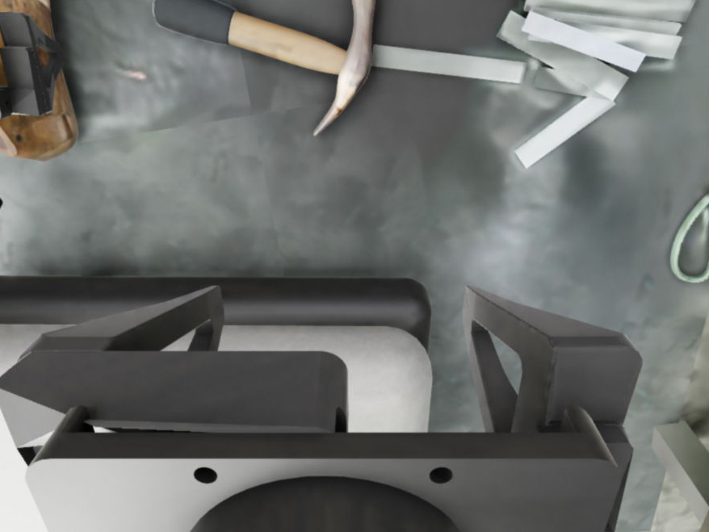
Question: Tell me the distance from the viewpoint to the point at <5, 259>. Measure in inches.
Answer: 22.1 inches

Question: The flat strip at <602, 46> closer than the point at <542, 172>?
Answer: yes

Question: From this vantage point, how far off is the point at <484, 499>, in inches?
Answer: 3.5 inches

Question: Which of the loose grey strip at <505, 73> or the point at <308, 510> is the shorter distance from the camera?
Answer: the point at <308, 510>

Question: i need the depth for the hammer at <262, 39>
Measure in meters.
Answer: 0.431 meters

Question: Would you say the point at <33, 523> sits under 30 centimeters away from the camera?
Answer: no

